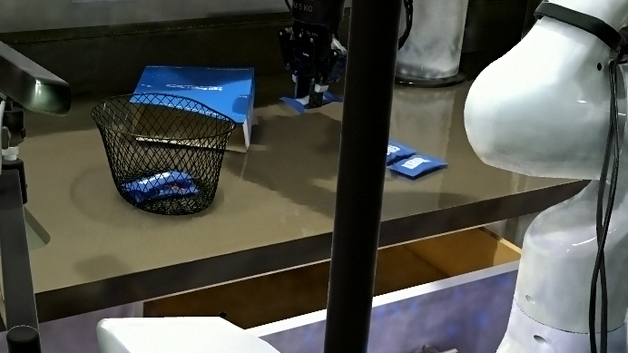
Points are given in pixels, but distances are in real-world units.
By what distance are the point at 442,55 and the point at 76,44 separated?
0.665 metres

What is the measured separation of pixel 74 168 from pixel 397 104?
24.58 inches

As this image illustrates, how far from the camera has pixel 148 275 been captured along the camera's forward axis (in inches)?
46.45

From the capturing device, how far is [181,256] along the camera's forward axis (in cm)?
121.5

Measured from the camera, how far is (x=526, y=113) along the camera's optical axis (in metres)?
0.902

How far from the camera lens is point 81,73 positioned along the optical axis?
1710mm

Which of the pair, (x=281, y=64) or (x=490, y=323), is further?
(x=281, y=64)

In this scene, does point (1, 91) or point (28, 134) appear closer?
point (1, 91)

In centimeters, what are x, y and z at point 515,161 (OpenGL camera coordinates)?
(17.9, 1.4, -92.5)

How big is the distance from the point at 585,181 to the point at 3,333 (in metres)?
0.886

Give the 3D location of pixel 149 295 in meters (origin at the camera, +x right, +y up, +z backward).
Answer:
(-0.191, -0.138, -1.191)

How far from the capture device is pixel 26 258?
805mm

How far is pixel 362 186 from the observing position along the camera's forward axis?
63.9cm

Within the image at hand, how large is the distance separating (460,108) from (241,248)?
2.309 feet

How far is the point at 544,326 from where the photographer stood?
3.237 ft

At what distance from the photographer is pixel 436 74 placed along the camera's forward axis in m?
1.927

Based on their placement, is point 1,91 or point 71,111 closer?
point 1,91
